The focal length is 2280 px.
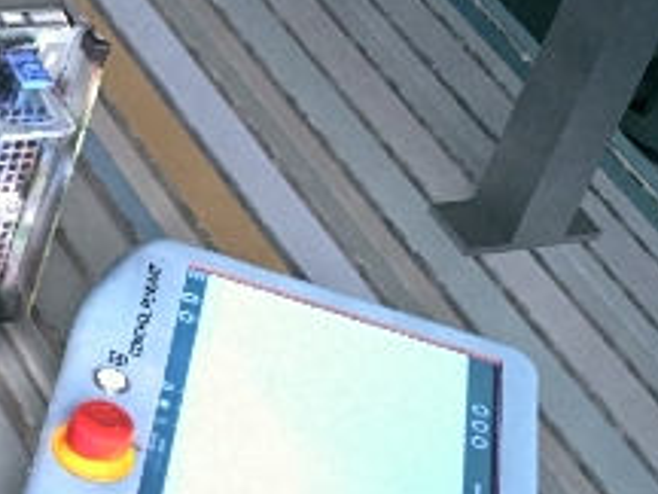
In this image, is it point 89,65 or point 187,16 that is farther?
point 187,16

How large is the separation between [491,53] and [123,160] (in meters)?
0.317

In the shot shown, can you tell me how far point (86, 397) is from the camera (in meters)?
1.025

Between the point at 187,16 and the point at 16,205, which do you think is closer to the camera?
the point at 16,205

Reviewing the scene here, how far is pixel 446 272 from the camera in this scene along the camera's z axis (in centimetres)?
125.8

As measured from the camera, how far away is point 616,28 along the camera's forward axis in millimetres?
1206

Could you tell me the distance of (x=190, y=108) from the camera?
1304 mm

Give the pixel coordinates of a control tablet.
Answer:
[348,452]

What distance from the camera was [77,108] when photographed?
1.034m

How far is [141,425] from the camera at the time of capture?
3.356 feet

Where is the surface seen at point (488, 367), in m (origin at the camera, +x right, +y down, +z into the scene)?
(0.080, 0.060, 1.146)

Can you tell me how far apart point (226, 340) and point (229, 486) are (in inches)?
4.05

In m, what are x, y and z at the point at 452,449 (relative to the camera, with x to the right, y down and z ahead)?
(0.058, 0.096, 1.085)

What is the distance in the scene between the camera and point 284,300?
1.136 m

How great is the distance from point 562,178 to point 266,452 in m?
0.310

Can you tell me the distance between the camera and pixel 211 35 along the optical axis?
1.373 m

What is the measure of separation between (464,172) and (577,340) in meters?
0.157
